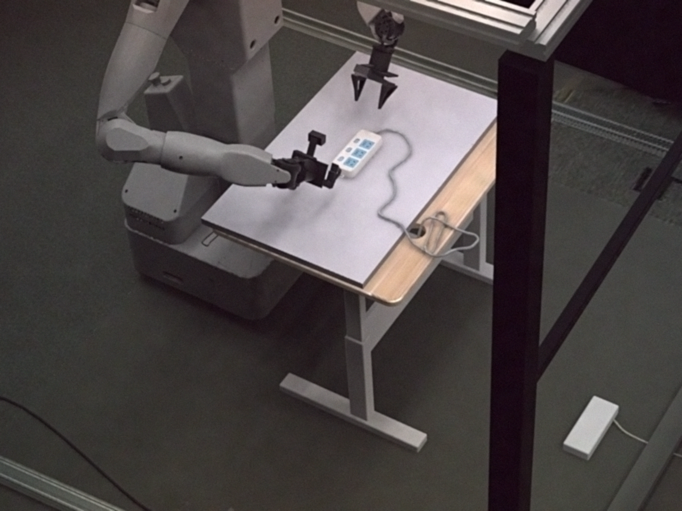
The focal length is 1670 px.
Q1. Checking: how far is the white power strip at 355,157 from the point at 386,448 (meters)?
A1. ~0.84 m

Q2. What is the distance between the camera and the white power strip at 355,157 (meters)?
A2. ~4.59 m

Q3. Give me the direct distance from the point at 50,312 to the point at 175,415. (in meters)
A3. ~0.60 m

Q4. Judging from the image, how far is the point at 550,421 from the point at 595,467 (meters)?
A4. ~0.20 m

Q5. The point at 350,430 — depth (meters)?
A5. ~4.82 m

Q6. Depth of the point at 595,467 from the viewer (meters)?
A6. ~4.68 m

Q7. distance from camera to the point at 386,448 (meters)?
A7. ~4.77 m

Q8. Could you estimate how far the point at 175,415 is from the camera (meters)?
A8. ~4.89 m

